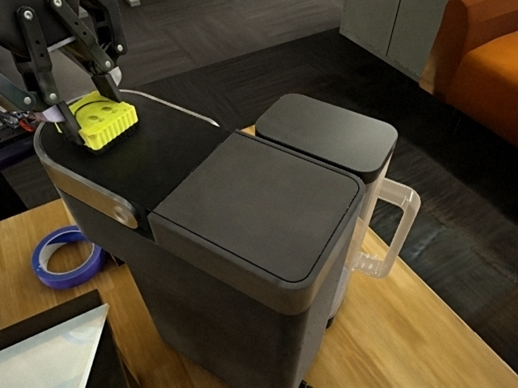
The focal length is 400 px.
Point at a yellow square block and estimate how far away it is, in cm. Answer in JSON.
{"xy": [116, 118], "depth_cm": 33.6}
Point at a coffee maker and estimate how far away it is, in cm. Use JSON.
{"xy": [213, 289], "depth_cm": 31.5}
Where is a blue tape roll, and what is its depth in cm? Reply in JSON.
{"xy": [40, 261], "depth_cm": 59.9}
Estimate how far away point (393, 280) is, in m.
0.603
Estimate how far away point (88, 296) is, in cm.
37.1
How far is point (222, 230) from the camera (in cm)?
28.2
